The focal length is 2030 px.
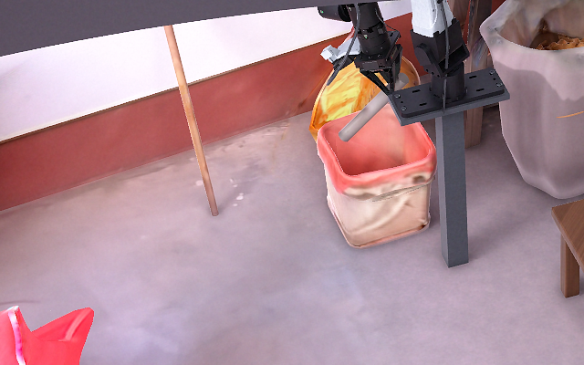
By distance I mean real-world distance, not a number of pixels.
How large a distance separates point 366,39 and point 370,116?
0.187 meters

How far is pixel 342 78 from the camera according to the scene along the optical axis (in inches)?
166.88

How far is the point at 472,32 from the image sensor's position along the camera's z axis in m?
4.105

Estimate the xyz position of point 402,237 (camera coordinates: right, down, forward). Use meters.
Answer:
(0.222, 0.111, 4.068)

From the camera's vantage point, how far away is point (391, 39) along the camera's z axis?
381.5cm

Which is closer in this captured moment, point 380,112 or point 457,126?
point 457,126

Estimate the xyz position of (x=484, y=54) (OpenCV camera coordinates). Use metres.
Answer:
(0.394, -0.262, 4.139)

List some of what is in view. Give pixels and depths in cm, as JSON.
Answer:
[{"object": "grey tube", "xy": [365, 118], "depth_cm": 390.4}, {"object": "wooden stick", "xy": [172, 48], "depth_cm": 400.8}]

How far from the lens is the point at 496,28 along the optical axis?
156.95 inches

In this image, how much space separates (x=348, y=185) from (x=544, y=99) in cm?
41.3

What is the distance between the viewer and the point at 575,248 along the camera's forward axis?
12.163ft

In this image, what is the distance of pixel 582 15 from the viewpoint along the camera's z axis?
410.9 centimetres

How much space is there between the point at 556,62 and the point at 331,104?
0.552m

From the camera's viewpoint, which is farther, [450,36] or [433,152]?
[433,152]

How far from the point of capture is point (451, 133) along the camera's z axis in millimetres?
3765

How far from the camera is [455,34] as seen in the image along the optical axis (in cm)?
364.5

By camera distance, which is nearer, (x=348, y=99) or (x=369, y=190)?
(x=369, y=190)

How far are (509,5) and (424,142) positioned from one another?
1.065ft
